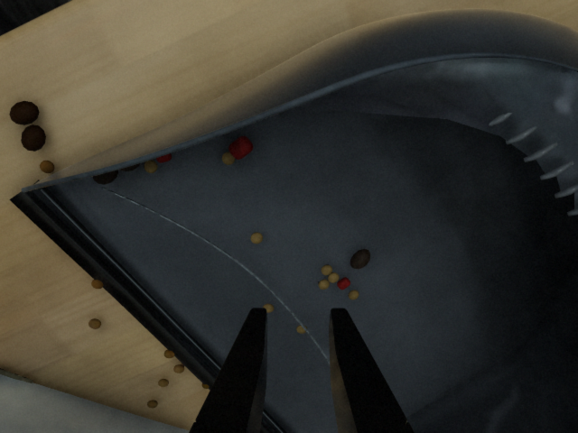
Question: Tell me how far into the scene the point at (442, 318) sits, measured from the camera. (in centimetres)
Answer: 23.5 centimeters

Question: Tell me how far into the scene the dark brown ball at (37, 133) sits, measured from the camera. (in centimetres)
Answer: 17.0 centimeters

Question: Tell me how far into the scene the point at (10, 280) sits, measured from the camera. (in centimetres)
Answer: 20.0 centimeters

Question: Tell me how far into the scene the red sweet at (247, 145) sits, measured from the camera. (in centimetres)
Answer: 17.6 centimeters

